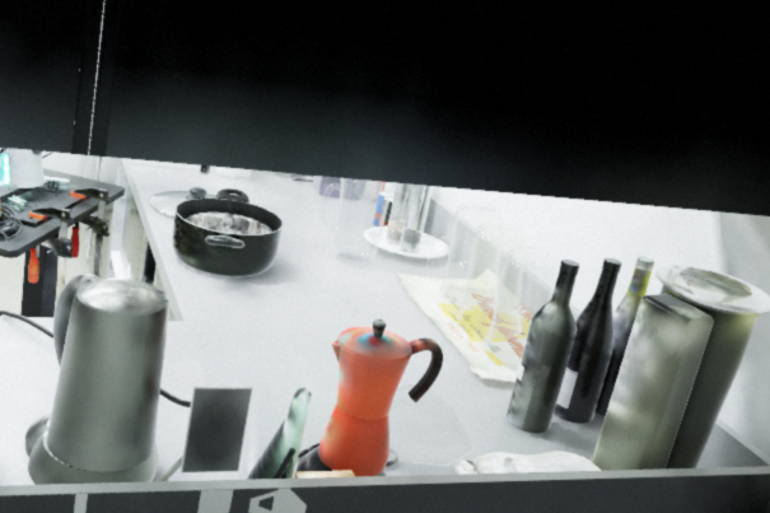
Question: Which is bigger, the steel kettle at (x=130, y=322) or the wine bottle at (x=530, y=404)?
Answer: The wine bottle

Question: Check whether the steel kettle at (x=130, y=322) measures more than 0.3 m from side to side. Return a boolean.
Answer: False

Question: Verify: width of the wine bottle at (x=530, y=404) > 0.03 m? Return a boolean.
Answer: True

